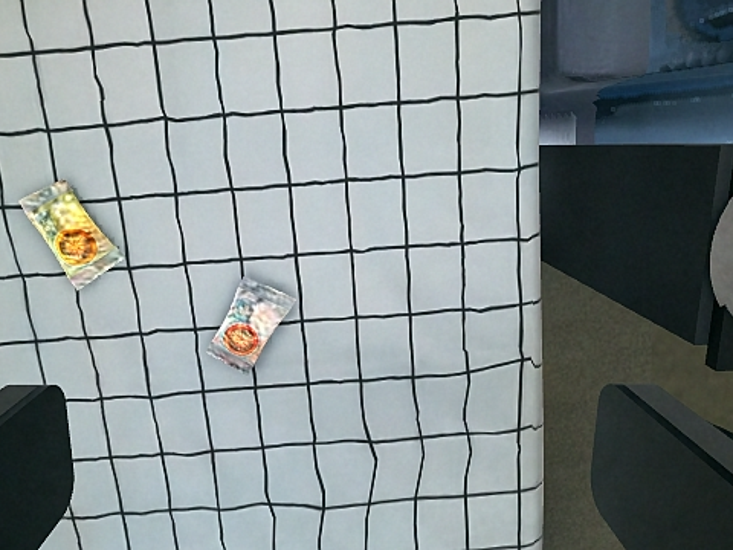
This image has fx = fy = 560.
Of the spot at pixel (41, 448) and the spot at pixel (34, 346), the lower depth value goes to the spot at pixel (41, 448).
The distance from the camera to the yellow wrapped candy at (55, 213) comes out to 14.0in.
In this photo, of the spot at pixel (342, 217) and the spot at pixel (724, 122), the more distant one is the spot at pixel (724, 122).
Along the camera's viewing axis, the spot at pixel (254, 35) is 13.8in out.
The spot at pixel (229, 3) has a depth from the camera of 13.6in.
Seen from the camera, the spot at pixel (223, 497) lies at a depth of 16.5in.
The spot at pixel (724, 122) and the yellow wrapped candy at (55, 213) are 30.4in apart.
